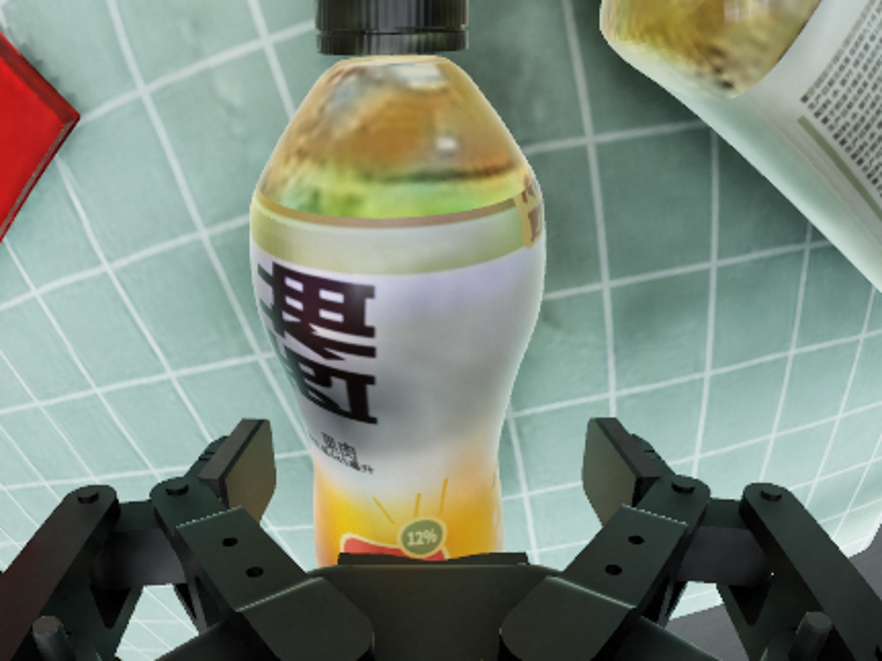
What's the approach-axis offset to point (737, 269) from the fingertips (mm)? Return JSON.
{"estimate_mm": 26}

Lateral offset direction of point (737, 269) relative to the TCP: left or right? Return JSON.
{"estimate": "right"}

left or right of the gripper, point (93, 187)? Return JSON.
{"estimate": "left"}

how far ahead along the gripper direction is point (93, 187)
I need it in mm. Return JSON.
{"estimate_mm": 13}

